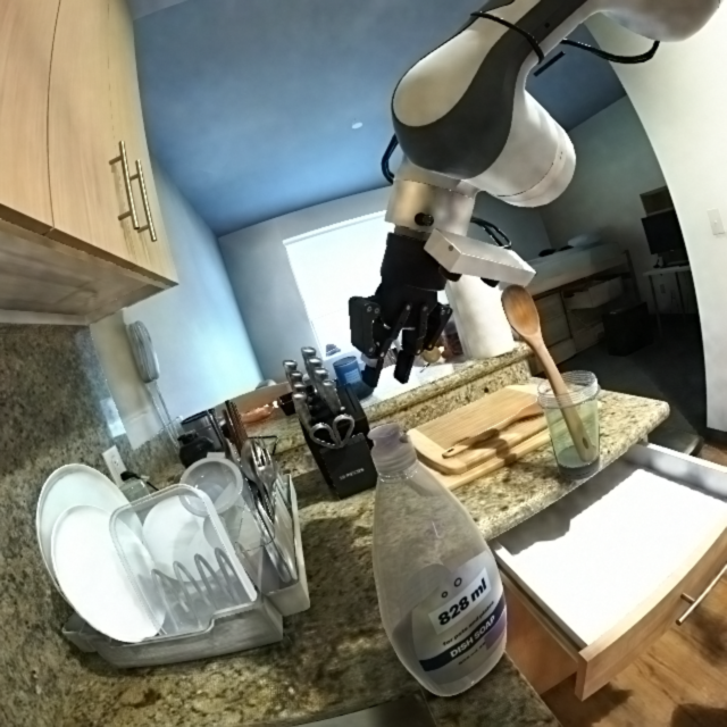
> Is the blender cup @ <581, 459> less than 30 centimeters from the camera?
no
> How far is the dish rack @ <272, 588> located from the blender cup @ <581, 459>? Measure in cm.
47.1
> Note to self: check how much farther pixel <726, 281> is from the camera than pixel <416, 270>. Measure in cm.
68.1
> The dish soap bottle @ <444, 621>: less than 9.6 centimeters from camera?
no
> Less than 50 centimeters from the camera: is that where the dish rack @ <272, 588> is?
yes
